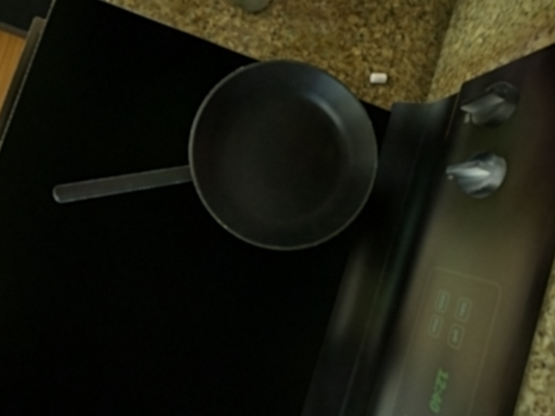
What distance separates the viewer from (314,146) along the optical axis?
1.831 feet

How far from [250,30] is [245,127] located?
0.636ft

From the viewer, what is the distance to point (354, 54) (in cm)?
62.3

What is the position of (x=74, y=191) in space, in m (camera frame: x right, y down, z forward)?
(-0.269, -0.023, 0.438)

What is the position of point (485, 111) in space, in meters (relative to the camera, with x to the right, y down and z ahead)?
(0.244, -0.114, 0.389)

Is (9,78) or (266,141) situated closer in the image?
(266,141)

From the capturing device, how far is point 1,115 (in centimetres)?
55.2

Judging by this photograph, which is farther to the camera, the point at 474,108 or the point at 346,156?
the point at 346,156

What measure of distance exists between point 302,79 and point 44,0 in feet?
3.948

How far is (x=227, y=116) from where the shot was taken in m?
0.532

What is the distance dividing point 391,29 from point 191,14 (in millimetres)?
373

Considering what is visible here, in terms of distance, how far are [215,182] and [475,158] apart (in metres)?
0.356

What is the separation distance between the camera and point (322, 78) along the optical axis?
0.517 meters

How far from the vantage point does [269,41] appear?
600 mm

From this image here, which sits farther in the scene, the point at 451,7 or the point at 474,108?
the point at 451,7

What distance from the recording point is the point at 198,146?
0.492m

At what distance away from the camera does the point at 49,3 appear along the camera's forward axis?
1.176 metres
